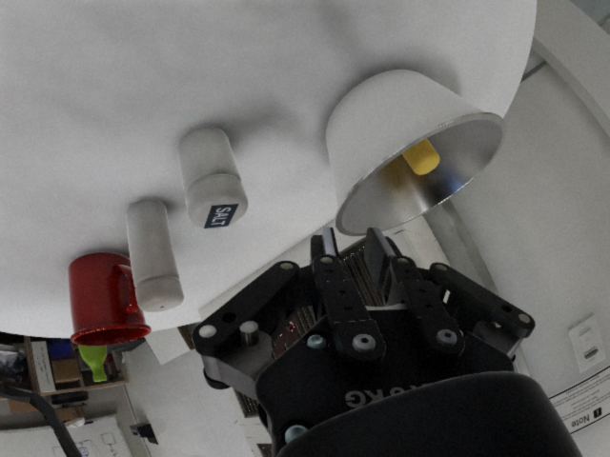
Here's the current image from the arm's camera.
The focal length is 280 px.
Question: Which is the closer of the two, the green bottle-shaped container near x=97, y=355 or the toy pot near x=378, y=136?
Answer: the toy pot

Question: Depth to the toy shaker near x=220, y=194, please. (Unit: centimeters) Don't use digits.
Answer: fifteen centimetres

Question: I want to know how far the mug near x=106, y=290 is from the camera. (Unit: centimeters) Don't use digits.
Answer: twenty-two centimetres

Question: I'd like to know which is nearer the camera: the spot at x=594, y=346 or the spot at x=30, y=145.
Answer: the spot at x=30, y=145

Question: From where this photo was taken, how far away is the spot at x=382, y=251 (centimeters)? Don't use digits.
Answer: fourteen centimetres

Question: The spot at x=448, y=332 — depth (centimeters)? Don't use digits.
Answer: seven centimetres

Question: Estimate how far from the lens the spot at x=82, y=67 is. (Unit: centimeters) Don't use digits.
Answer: nine centimetres

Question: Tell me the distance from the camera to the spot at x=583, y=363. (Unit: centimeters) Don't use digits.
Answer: thirty-five centimetres

